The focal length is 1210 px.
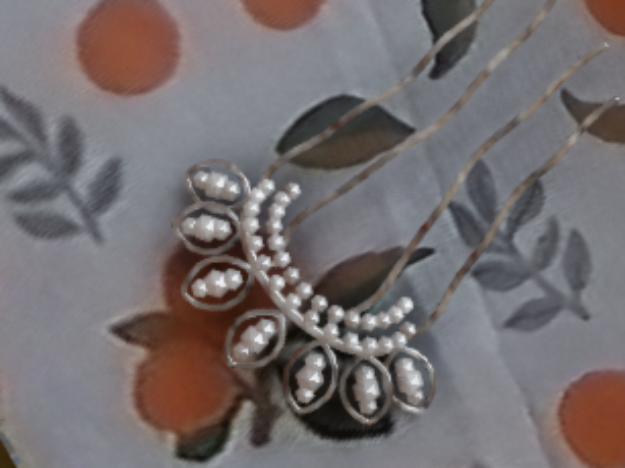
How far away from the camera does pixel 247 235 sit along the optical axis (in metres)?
0.25

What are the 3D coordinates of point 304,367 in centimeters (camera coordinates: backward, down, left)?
(-24.9, 2.7, 0.1)

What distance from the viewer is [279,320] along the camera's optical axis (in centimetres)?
25.0

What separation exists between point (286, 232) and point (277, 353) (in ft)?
0.08

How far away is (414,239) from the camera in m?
0.25

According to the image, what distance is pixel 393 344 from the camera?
0.815 feet

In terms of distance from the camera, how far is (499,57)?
24.6 cm

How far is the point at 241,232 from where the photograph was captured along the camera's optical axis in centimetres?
25.1

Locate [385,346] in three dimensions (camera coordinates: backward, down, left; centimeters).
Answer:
(-24.7, 2.3, -1.5)

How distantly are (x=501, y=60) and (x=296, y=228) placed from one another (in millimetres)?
55

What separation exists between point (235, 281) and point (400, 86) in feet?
0.17

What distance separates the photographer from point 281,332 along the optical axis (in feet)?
0.82

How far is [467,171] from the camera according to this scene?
24.7cm

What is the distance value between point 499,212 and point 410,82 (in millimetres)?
33

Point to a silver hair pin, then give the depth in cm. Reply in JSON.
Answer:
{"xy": [249, 202], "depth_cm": 25.0}
